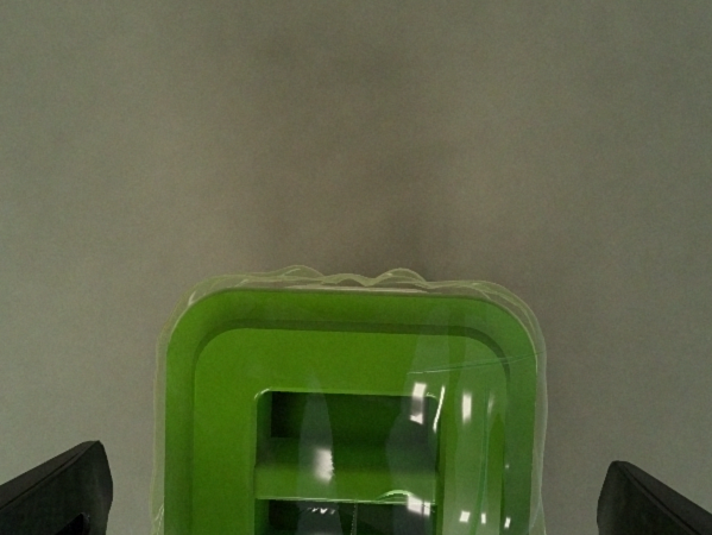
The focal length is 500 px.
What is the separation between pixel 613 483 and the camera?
0.287 ft

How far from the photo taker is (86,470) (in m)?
0.085

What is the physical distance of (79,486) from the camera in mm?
82

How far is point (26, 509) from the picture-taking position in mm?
69

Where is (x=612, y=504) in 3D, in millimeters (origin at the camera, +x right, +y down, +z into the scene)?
(45, 42, 86)

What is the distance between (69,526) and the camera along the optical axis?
0.084 meters

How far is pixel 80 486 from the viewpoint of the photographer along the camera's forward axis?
0.269 ft

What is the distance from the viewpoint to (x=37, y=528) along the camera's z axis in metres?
0.072

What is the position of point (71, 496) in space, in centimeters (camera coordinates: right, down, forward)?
(-4.6, 3.7, 8.0)

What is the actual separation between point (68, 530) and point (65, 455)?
13 mm

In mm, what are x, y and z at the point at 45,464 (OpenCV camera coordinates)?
(-51, 33, 81)

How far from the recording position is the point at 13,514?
2.63 inches

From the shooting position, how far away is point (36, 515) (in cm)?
7.2
